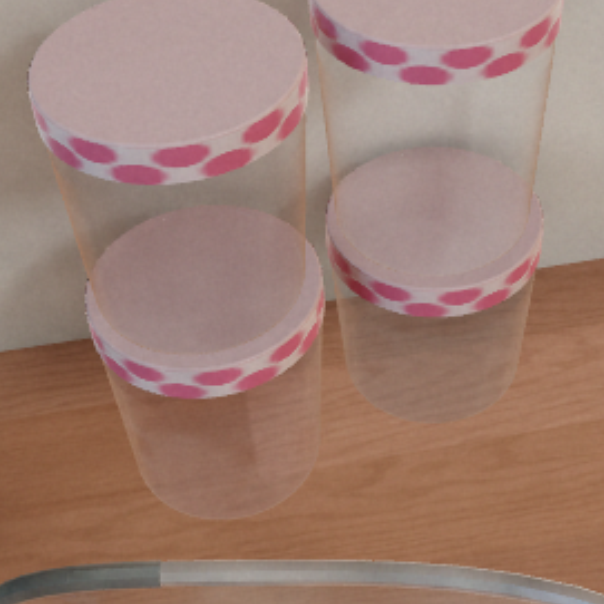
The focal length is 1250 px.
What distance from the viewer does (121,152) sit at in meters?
0.353

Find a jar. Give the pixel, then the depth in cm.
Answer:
[391,346], 48.2 cm

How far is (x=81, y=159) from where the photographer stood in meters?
0.362

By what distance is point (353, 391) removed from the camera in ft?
1.742

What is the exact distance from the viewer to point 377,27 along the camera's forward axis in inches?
15.17

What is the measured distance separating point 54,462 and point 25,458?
0.041 feet

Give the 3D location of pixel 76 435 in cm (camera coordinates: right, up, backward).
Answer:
(-9.2, -5.5, -52.4)

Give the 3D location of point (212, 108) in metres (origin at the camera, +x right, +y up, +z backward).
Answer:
(-0.026, 0.056, -0.361)

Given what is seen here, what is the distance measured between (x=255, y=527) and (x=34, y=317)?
0.141 meters

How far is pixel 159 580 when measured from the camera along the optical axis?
34.7cm

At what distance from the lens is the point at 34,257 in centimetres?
52.4

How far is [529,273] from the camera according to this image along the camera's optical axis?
0.469 m

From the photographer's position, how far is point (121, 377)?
0.436m

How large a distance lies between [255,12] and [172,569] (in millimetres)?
173
